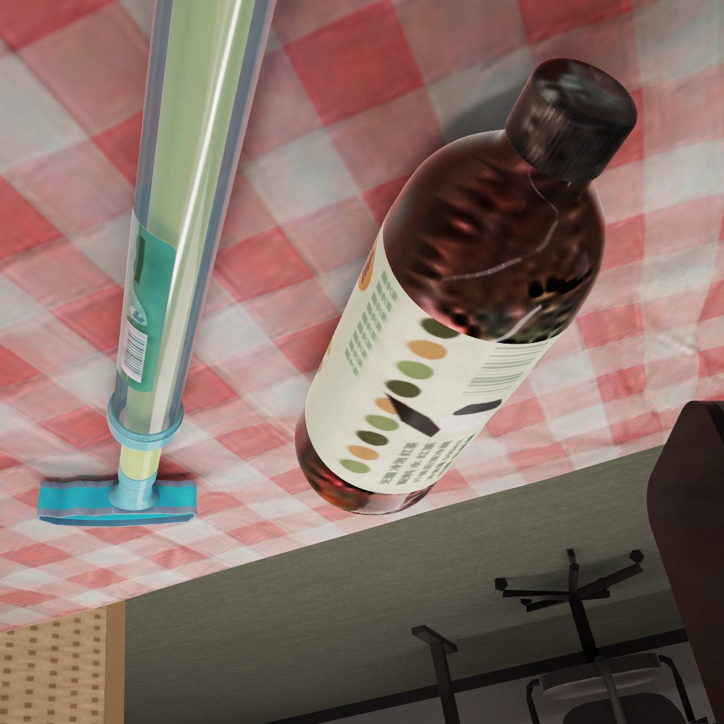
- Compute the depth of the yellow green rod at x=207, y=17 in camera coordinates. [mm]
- The yellow green rod at x=207, y=17 sits about 159 mm away.
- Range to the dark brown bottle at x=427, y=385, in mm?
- The camera is 237 mm from the dark brown bottle at x=427, y=385.
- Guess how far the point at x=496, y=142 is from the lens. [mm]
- It's 203 mm away.
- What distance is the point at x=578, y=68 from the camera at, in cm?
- About 19.2 cm.
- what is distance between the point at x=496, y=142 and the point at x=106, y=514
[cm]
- About 27.3 cm, straight-line.
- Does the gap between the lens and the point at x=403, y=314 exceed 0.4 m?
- no
